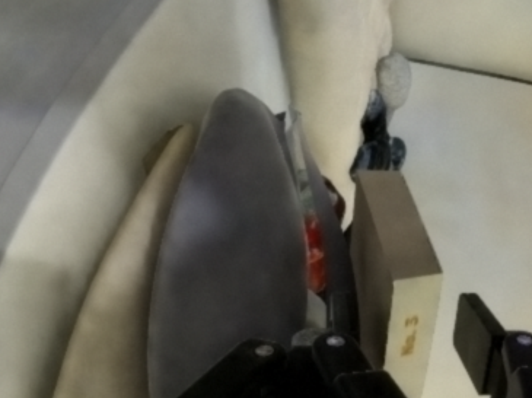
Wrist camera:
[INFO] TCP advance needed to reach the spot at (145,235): 0.009 metres
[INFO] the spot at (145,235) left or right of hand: left
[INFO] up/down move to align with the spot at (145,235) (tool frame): 0.027 metres up
